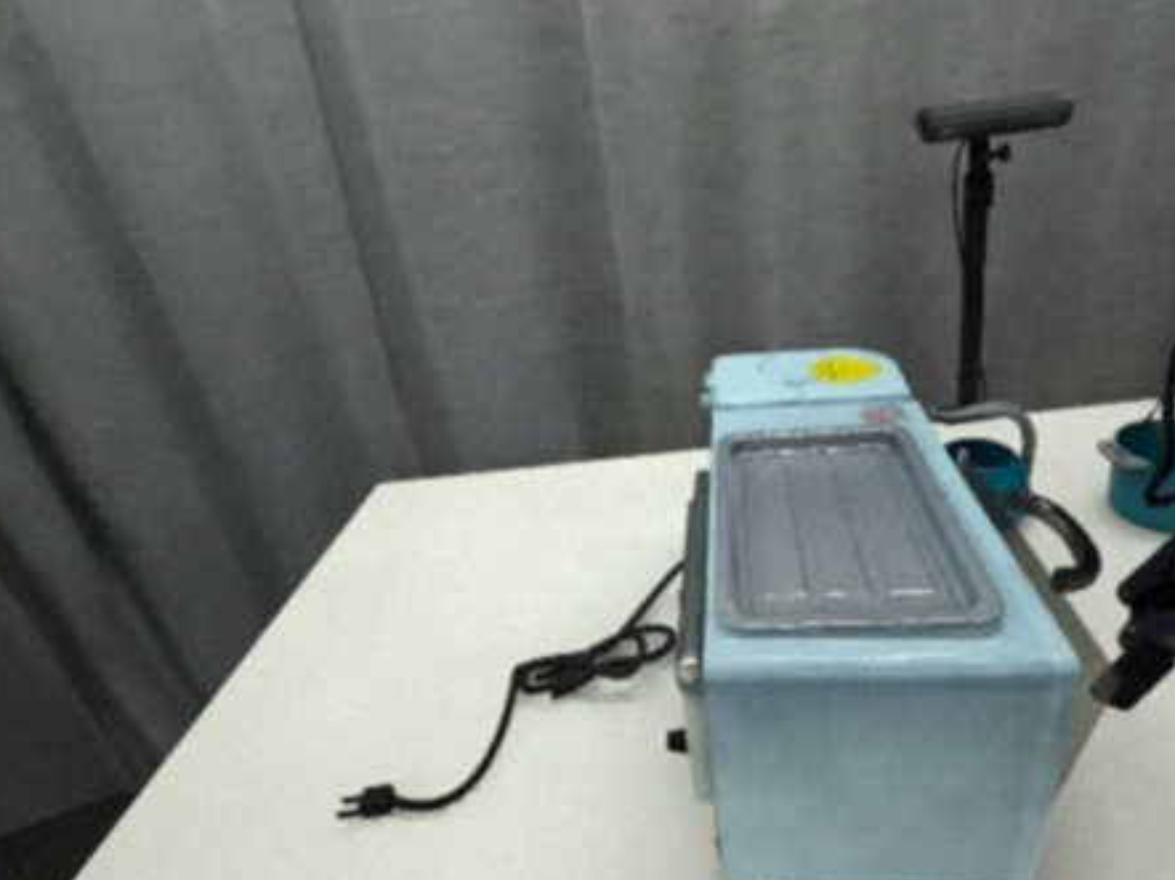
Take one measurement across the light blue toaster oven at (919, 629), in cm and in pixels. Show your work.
Actual span ~ 21.9 cm
Opposite edges: (680, 612), (1097, 643)
Span in pixels = sqrt((1097 - 680)**2 + (643 - 612)**2) = 418 px
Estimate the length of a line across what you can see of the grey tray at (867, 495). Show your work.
Actual span ~ 14.6 cm
Opposite edges: (715, 529), (959, 523)
Span in pixels = sqrt((959 - 715)**2 + (529 - 523)**2) = 244 px
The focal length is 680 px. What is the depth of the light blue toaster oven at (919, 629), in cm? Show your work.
Distance from the camera = focal length * actual span / span in pixels = 680 * 21.9 / 418 = 35.6 cm
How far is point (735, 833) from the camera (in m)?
0.391
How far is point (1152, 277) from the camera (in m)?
1.056
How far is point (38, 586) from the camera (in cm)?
133.0
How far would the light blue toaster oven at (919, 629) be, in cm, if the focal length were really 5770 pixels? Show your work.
Distance from the camera = focal length * actual span / span in pixels = 5770 * 21.9 / 418 = 302.3 cm
